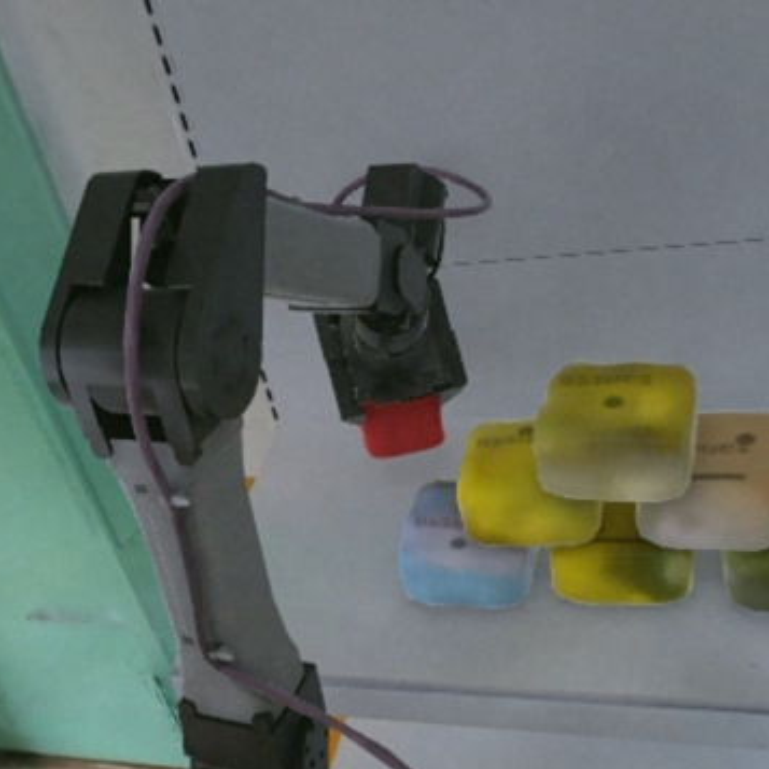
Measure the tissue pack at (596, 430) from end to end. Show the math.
True span ≈ 10.6 cm
Edge pixels: (534, 430), (695, 430)
Apparent span = 695 − 534 = 161 px
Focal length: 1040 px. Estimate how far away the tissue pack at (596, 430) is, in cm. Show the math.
Depth = focal length × true span / apparent span = 1040 × 10.6 / 161 = 68.5 cm
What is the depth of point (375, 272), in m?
0.671
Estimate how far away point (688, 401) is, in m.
0.712
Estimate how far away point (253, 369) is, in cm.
51.6
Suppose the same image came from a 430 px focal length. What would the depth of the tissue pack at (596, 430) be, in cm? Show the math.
Depth = focal length × true span / apparent span = 430 × 10.6 / 161 = 28.3 cm
